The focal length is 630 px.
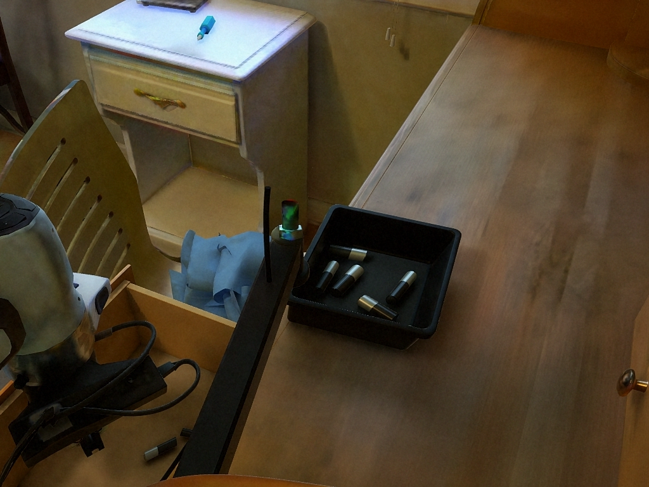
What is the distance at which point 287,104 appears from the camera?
158.2 centimetres

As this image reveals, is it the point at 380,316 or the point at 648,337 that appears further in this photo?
the point at 380,316

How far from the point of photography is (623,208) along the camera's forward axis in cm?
87.3

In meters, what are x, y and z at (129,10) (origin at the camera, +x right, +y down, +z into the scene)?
(-0.471, -0.562, 1.519)

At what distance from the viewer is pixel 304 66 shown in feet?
5.272

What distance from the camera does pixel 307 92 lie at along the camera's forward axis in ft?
5.490

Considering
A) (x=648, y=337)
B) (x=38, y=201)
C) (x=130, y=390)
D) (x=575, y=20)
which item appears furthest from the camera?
(x=575, y=20)

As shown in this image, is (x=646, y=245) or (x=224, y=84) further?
(x=224, y=84)

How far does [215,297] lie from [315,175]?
3.047 feet

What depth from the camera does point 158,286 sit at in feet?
3.981

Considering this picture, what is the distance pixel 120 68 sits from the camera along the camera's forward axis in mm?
1454

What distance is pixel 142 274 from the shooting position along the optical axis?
118.3 centimetres

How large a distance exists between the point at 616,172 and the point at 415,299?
420 mm

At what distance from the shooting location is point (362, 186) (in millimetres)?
918

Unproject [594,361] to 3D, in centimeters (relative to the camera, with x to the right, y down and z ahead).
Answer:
(29.2, 12.7, 68.0)

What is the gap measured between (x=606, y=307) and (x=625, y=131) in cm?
41.0

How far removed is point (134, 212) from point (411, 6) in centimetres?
79.3
